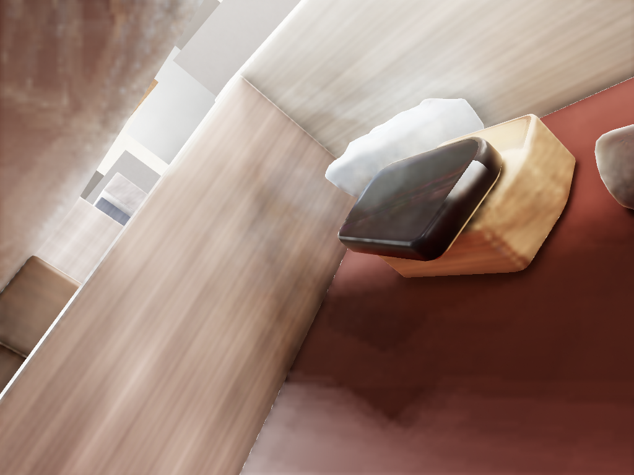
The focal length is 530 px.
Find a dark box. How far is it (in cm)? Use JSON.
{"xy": [422, 189], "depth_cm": 18.9}
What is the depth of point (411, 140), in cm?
23.6
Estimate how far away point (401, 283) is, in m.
0.237
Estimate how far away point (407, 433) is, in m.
0.177
